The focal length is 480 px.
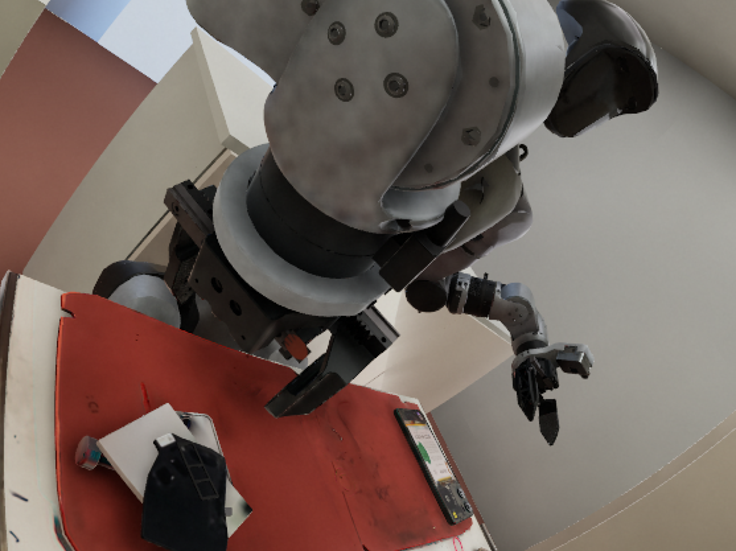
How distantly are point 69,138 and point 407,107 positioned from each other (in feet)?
6.64

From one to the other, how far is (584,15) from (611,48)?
50 mm

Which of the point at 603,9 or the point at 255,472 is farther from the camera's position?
the point at 603,9

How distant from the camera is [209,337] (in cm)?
56.1

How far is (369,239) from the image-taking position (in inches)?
5.08

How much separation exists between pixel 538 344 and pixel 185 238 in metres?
0.59

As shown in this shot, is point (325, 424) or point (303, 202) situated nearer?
point (303, 202)

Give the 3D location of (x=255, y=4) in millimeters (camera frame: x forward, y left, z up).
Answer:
(98, 26, 64)

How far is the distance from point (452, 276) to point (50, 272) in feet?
2.82

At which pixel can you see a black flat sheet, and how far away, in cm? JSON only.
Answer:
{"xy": [171, 506], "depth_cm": 21.8}

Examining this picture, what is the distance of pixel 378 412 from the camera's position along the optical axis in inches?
21.57

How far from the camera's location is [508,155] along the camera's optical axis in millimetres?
457

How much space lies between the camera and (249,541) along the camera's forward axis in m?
0.28

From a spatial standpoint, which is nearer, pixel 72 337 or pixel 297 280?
pixel 297 280

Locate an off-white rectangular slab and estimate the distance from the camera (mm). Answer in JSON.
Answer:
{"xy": [119, 445], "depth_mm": 221}

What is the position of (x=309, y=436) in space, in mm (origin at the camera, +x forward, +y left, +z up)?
(410, 50, -146)

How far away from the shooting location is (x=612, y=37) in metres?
0.36

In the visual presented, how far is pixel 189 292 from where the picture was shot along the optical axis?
0.760ft

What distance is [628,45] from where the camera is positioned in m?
0.35
